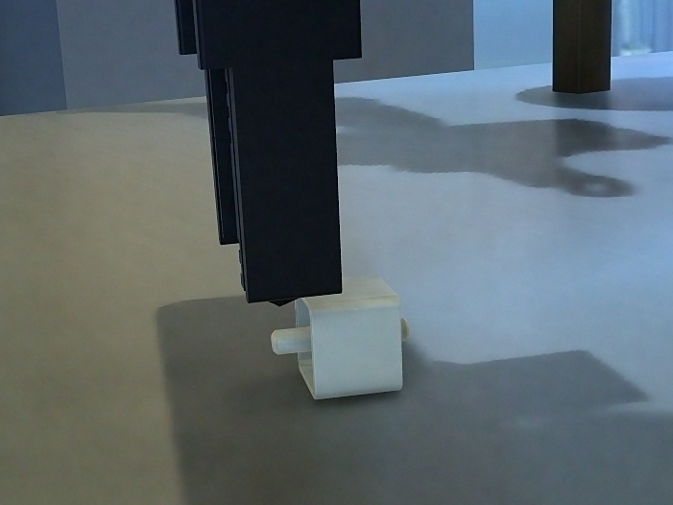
What's the depth to the white tape hub insert at column 368, row 350? Use a full sentence. -> Along the camera's viewing axis, the white tape hub insert at column 368, row 350 is 194mm out.
Measure pixel column 52, row 83 to the white tape hub insert at column 368, row 350, straight line. Use a full sentence. -> The actual distance between pixel column 52, row 83 and the white tape hub insert at column 368, row 350 is close to 1606mm.
In the actual world, pixel column 648, row 109 is how far from pixel column 332, row 169? Tell me briefly. -> Pixel column 648, row 109 and pixel column 332, row 169 are 457mm apart.
Could you figure out which of pixel column 648, row 109 and pixel column 321, row 381 is farther away? Use a full sentence. -> Of pixel column 648, row 109 and pixel column 321, row 381, the camera is farther from pixel column 648, row 109.
